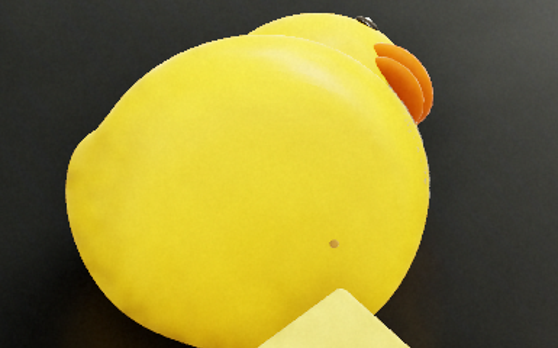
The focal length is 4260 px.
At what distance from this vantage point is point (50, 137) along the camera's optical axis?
614mm

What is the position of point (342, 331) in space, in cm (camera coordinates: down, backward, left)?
(2.0, -55.1, -0.8)

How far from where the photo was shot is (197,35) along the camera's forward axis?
625 mm

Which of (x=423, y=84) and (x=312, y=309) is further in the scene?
(x=423, y=84)

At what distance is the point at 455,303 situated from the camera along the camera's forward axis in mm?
596

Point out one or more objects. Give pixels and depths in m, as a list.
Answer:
- yellow rubber duck [322, 119]: 0.567 m

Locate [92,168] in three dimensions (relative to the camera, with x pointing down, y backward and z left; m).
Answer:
(-0.001, -0.573, 0.025)

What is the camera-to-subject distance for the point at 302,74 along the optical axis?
1.858 ft

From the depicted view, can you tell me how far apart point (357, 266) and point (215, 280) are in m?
0.019

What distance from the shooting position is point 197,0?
62.9 cm

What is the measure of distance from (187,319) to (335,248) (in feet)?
0.074

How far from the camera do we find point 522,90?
2.031 ft

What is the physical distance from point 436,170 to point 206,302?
0.163 ft

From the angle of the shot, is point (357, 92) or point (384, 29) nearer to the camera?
point (357, 92)

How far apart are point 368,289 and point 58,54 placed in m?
0.071

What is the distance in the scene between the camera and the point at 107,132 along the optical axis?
57.2 centimetres

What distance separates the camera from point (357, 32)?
0.590 m

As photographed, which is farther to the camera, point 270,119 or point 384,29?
point 384,29
